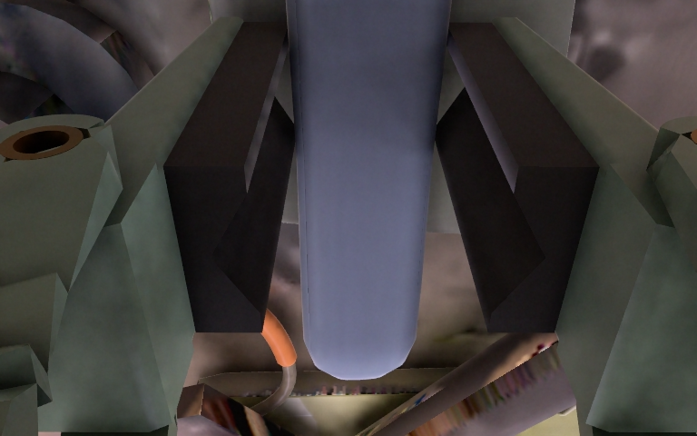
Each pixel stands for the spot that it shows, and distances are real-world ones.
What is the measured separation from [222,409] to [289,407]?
0.117 feet

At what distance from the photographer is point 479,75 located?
74 mm

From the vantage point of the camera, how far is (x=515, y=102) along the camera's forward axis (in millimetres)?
67

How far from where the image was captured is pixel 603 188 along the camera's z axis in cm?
5.3

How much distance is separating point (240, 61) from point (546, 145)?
0.043 m

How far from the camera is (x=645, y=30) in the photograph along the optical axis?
13.5cm

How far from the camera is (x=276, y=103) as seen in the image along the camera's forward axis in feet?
0.331

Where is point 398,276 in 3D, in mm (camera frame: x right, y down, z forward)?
(10, 11, 113)

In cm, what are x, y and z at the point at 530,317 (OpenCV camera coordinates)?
(2.0, 1.1, 6.4)

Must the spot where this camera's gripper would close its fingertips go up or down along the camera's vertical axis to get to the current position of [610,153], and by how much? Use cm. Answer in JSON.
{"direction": "down", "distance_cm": 1.6}

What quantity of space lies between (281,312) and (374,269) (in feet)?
0.260

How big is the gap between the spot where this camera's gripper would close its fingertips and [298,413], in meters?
0.129

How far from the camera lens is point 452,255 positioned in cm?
17.1

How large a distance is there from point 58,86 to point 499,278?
10.4cm

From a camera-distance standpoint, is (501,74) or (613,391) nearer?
(613,391)

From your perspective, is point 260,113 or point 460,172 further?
point 460,172

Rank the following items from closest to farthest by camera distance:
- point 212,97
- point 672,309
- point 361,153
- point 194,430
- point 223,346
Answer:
point 672,309
point 212,97
point 361,153
point 194,430
point 223,346

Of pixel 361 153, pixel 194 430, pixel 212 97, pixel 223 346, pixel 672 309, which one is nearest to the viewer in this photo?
pixel 672 309

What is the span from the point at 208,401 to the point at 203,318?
103mm

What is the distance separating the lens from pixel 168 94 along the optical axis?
0.216ft

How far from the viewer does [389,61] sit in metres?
0.089

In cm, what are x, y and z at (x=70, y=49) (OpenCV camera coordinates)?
(-5.9, -3.6, 12.3)

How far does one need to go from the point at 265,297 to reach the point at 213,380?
5.52 inches

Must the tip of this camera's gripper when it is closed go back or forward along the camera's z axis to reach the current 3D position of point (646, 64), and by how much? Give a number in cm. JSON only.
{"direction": "forward", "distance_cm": 4.0}

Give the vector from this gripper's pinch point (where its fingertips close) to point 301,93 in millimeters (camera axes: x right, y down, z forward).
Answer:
(-11, 2, -7)

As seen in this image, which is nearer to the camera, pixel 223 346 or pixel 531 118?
pixel 531 118

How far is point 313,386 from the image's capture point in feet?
0.626
